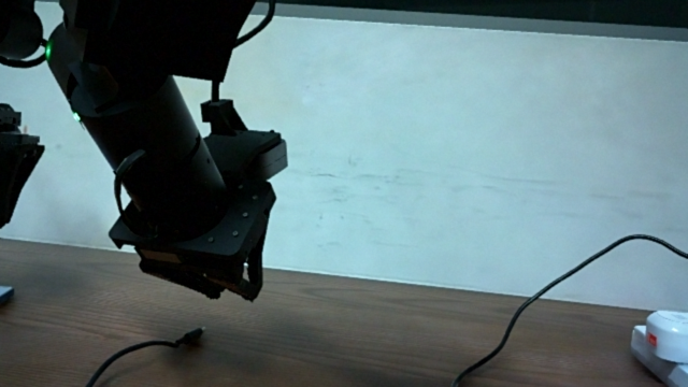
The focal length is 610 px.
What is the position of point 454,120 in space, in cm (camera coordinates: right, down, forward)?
(15.0, -9.9, 83.3)

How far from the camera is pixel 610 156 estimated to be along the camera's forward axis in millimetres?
810

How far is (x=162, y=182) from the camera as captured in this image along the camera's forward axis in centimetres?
36.1

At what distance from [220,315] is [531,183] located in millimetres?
449

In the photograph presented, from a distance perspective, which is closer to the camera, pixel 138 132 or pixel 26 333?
pixel 138 132

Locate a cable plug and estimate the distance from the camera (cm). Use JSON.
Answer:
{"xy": [190, 334], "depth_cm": 52.7}

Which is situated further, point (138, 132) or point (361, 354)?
point (361, 354)

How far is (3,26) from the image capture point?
56.2cm

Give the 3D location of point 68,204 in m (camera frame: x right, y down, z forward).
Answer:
(-0.408, 0.017, 0.905)

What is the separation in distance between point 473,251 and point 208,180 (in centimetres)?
53.0

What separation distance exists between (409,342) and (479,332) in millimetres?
96

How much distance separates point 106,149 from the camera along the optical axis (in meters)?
0.347

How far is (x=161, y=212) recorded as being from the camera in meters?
0.379

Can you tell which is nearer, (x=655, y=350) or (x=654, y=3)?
(x=655, y=350)

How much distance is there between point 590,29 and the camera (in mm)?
849

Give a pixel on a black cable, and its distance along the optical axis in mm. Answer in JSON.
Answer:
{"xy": [568, 274], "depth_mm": 575}

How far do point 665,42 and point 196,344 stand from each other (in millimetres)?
691

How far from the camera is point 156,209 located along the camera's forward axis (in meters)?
0.377

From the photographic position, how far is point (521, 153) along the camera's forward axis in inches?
32.43
